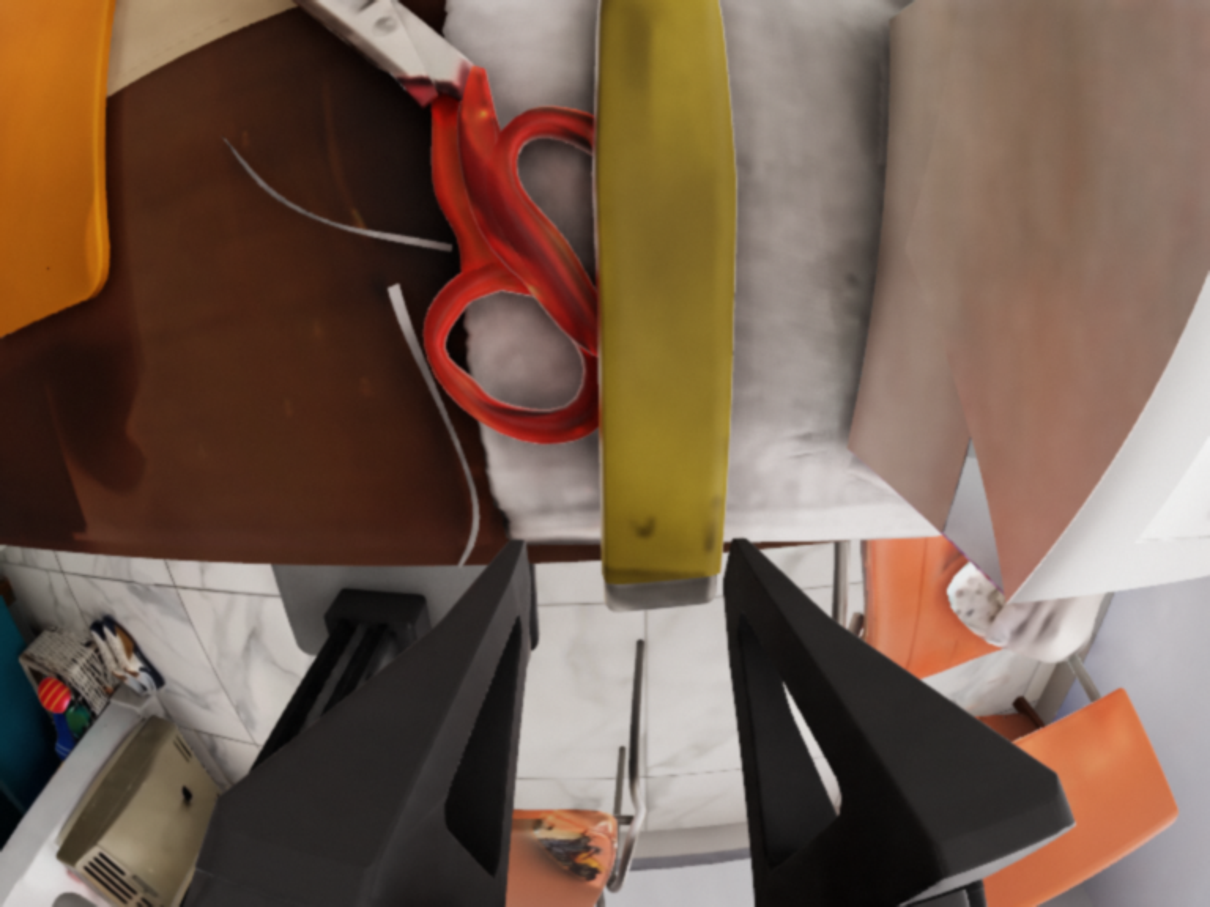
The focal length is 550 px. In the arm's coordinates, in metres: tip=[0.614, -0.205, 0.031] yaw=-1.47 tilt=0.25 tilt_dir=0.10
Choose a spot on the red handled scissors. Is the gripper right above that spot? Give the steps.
Red handled scissors: pixel (479, 197)
Going straight down, the gripper lands at: (627, 543)
Error right in the picture ~ -0.031 m
Error up in the picture ~ 0.071 m
Picture right, in the arm's axes = (cos(yaw), sin(yaw)) = (cos(-1.47), sin(-1.47)) = (0.101, -0.995)
Picture up, in the arm's axes = (-sin(yaw), cos(yaw)) = (0.995, 0.101)
Move = error right * picture right + error up * picture up = -0.031 * (0.101, -0.995) + 0.071 * (0.995, 0.101) = (0.068, 0.038) m
Goal = tip + move = (0.614, -0.205) + (0.068, 0.038) = (0.682, -0.167) m
Distance to move = sqrt(0.068**2 + 0.038**2) = 0.078 m
Lined up (within 0.02 m)? 0.078 >= 0.02, so no
